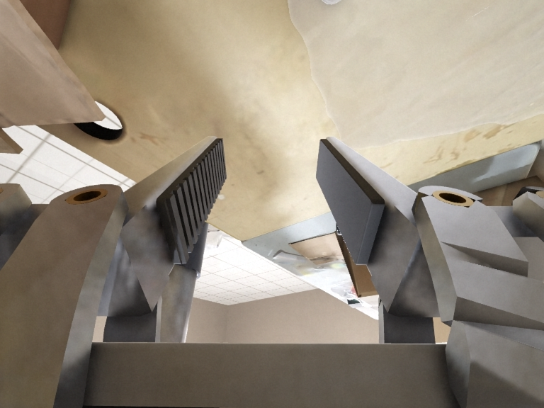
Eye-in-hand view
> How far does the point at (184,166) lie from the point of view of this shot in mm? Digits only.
67
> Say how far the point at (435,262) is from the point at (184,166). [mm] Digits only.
65
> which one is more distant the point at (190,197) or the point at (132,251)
point at (190,197)
